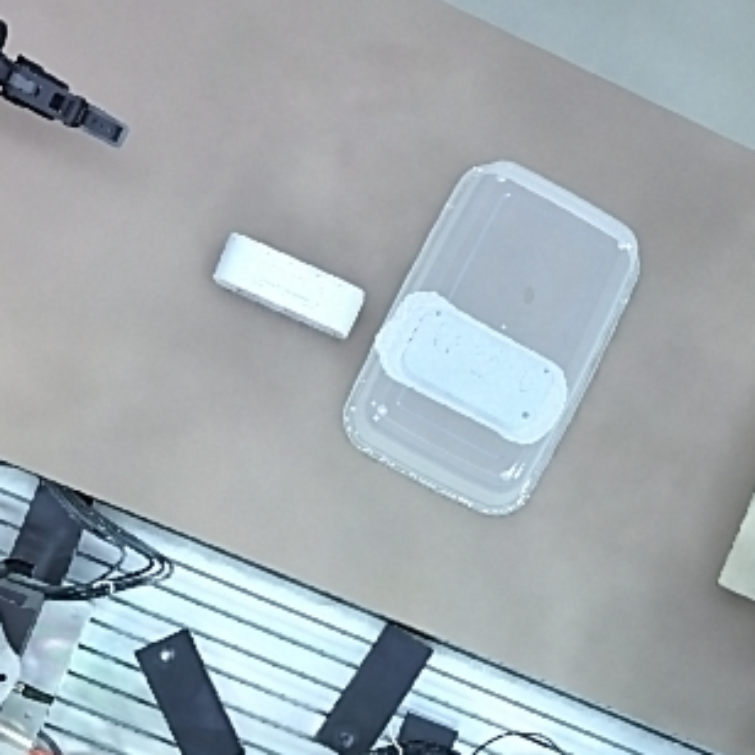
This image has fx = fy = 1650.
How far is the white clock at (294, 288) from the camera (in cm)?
154.9
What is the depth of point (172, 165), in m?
1.626
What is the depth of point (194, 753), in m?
1.771
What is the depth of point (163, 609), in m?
1.777
